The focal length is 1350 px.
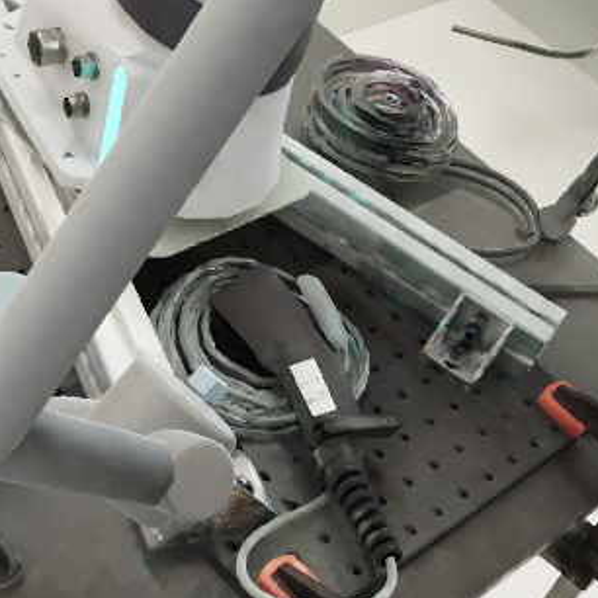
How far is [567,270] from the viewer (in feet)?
3.406

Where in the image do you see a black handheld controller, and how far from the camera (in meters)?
(298,354), 0.807 meters

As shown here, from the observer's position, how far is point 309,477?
79.3 centimetres

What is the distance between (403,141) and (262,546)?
37.3 centimetres

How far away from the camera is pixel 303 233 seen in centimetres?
94.3

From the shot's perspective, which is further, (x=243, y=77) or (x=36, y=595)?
(x=36, y=595)

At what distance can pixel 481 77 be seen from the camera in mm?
2680

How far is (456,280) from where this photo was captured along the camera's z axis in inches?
35.44

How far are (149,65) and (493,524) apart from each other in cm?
34.6

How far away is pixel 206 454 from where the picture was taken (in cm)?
34.0

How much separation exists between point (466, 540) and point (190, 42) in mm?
617

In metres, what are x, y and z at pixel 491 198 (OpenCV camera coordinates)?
(0.152, -0.079, 1.075)

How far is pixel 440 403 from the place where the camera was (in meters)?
0.873

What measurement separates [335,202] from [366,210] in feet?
0.074

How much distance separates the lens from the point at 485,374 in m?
0.907

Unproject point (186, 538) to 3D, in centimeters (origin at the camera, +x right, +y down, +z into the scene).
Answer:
(-6.1, 13.1, 73.1)

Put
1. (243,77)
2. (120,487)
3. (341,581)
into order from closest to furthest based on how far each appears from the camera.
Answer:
(243,77), (120,487), (341,581)
